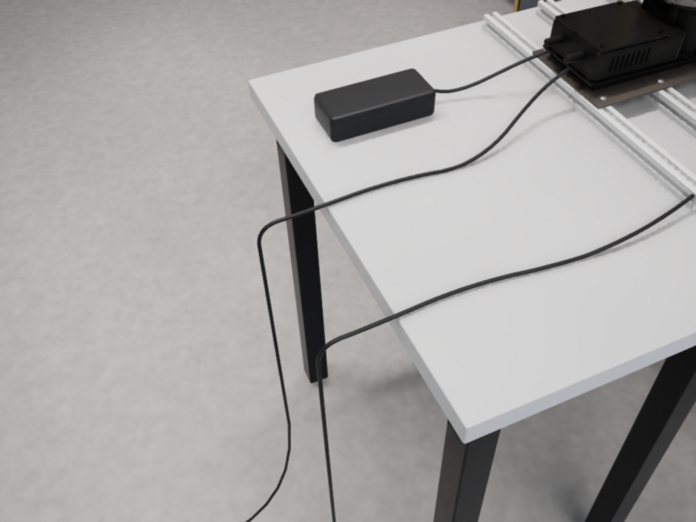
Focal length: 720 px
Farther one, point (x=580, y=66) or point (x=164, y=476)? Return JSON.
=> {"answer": "point (x=164, y=476)"}
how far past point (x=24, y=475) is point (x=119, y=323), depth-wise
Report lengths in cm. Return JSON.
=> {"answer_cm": 21.8}
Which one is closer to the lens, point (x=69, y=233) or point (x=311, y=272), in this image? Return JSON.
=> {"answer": "point (x=311, y=272)"}
